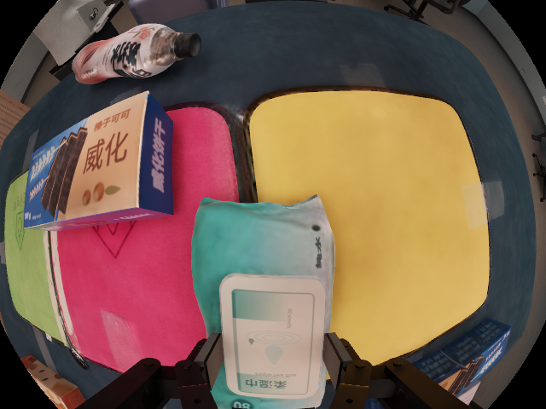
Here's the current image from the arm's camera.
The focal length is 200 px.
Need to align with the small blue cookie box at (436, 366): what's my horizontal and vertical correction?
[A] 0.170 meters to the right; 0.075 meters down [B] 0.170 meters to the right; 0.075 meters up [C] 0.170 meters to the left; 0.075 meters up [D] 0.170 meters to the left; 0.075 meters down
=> A
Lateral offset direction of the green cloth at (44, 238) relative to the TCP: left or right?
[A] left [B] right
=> A
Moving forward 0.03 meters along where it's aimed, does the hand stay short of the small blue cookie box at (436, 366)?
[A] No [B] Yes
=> A
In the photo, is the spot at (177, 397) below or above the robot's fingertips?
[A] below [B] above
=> A
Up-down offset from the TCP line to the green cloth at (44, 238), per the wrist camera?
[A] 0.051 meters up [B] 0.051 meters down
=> A
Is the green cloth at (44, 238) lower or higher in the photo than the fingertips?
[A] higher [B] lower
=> A
